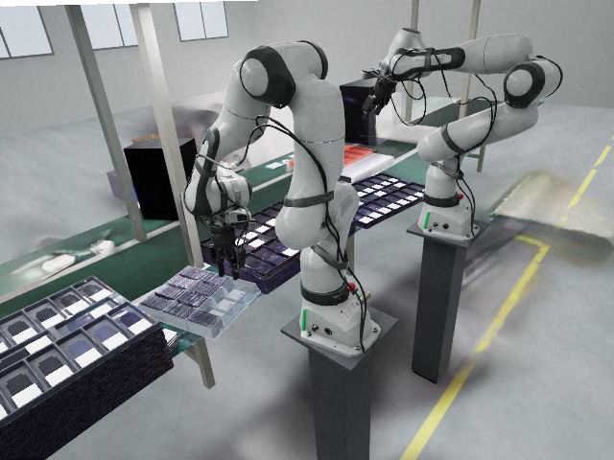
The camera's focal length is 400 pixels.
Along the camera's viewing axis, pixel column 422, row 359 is 6 ft out.
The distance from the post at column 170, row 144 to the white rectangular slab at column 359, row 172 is 4 ft.
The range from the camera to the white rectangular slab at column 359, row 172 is 7 ft.
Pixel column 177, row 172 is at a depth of 4 ft.
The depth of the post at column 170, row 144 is 4 ft.
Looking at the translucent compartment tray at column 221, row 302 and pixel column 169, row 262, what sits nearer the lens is the translucent compartment tray at column 221, row 302.
